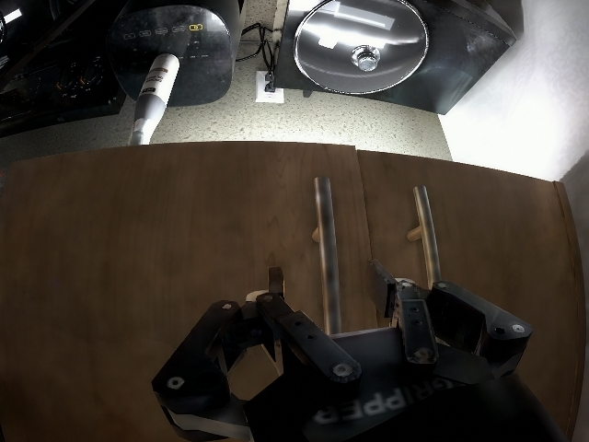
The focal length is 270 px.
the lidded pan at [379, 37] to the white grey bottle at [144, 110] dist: 41.4cm
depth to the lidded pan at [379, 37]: 38.0cm
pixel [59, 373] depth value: 14.0cm
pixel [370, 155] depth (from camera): 25.0cm
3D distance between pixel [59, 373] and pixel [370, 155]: 35.8cm
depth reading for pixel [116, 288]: 17.4cm
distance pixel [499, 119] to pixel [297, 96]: 50.9cm
